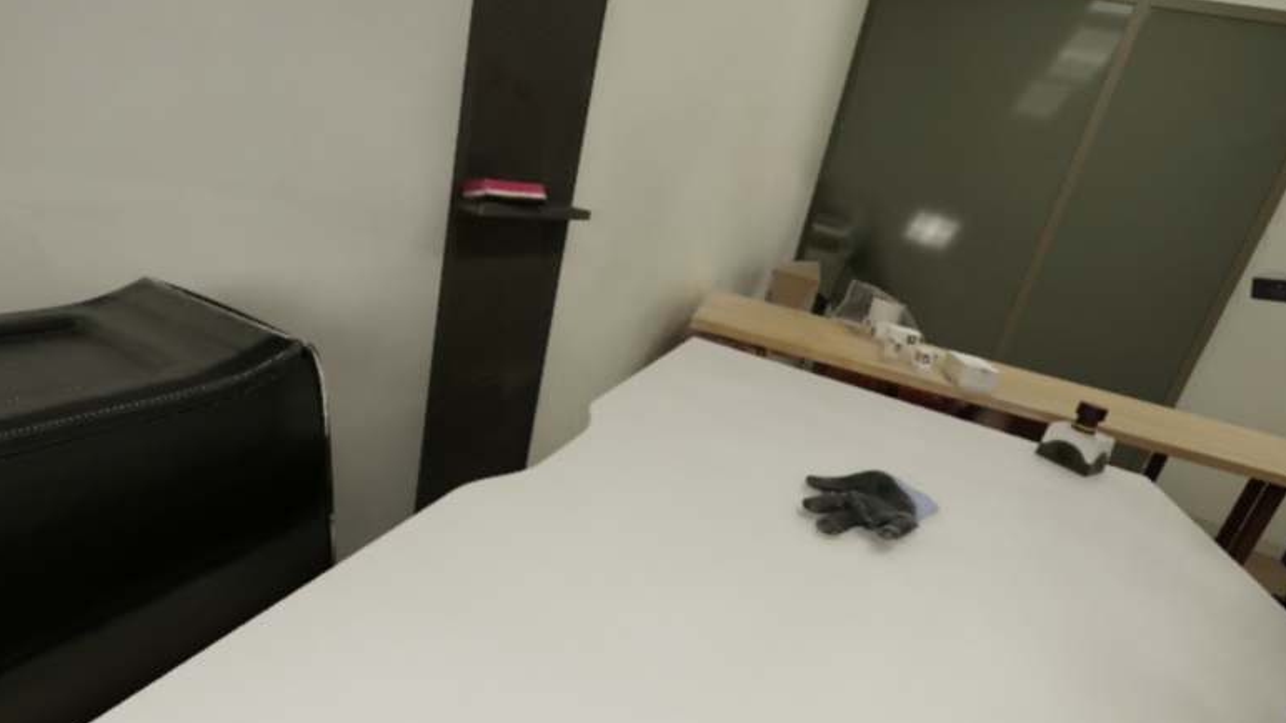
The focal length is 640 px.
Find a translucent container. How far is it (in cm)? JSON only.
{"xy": [873, 300], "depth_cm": 191.0}
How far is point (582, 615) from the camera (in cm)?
42.0
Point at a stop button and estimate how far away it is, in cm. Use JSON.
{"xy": [1063, 437], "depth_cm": 98.5}
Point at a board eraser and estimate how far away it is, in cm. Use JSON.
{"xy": [507, 194], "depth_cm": 90.3}
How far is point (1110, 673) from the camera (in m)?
0.50
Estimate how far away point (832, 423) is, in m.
0.92
